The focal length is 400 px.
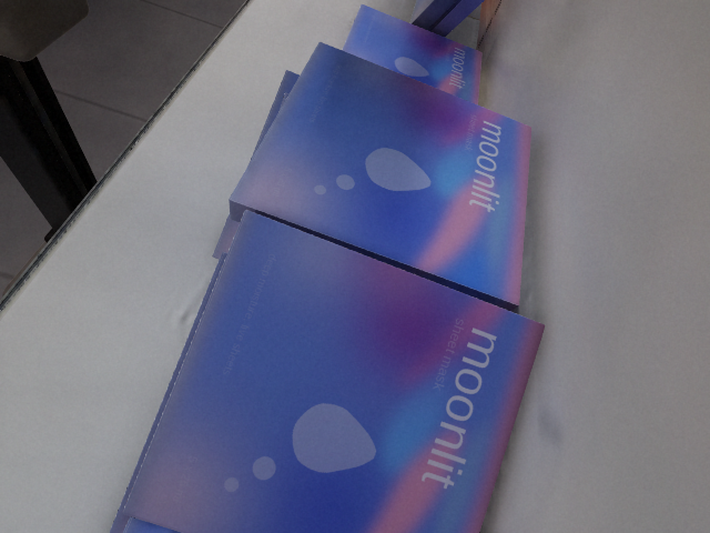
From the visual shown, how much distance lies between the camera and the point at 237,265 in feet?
0.602

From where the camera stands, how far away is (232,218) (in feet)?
0.692

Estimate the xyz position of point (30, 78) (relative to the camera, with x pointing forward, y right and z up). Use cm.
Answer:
(73.0, -59.2, 34.3)

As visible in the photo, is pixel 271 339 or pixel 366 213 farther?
pixel 366 213

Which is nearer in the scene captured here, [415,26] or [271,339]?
[271,339]

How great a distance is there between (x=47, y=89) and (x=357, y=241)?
2.834ft

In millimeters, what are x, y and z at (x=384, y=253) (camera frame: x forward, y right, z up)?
(203, 15, 6)

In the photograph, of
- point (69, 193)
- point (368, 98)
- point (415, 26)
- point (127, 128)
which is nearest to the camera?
point (368, 98)

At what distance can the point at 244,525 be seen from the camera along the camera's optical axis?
0.178 meters

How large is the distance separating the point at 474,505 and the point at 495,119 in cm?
23.1

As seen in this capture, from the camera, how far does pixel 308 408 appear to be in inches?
7.22

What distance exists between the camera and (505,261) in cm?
21.7

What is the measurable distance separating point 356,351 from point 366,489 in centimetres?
6.3

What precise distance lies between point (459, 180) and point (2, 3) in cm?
64.4

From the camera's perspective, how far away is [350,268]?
0.621ft

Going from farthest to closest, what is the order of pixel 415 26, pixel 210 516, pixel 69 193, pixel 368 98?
pixel 69 193, pixel 415 26, pixel 368 98, pixel 210 516

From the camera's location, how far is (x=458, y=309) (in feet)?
0.637

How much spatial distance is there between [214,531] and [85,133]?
1850 millimetres

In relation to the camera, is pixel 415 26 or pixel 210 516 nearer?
pixel 210 516

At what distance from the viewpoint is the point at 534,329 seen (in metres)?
0.198

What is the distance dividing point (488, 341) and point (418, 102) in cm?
16.0

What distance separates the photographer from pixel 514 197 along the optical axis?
0.793ft

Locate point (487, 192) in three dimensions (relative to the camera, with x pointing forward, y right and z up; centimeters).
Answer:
(23.8, 7.9, 4.4)
